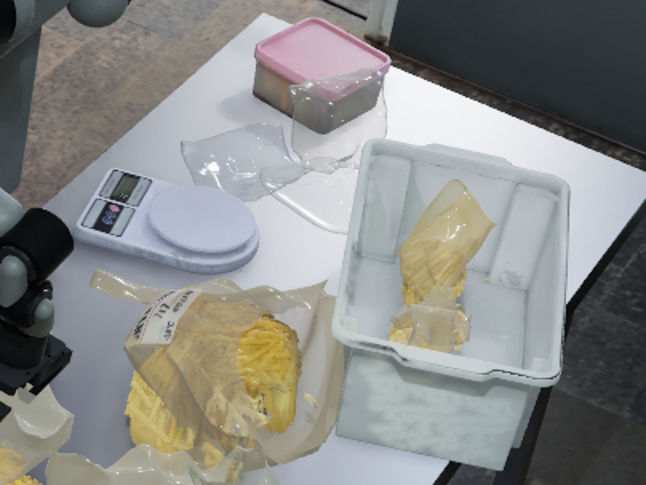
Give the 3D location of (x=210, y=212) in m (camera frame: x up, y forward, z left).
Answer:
(0.039, 3.367, 0.146)

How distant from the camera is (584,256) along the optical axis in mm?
3507

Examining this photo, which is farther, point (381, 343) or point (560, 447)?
point (560, 447)

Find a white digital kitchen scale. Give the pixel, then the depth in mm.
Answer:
(151, 232), 3337 mm

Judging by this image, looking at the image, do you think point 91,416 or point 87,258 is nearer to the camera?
point 91,416

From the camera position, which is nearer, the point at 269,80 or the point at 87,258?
the point at 87,258

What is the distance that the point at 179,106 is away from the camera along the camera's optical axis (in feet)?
11.915

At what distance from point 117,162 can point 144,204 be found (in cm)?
12.7

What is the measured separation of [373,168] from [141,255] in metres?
0.316

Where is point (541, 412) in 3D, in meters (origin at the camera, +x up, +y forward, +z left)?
(-0.252, 3.885, -0.325)

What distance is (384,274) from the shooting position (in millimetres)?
3386

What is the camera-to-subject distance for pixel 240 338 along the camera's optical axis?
310.0 cm

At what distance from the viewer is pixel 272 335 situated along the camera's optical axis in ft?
10.180

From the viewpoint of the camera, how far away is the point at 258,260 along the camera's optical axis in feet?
11.049

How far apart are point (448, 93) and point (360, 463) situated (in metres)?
0.870

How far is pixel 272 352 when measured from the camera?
3.085 m

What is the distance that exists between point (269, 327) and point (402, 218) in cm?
35.6

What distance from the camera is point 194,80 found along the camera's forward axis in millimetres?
3693
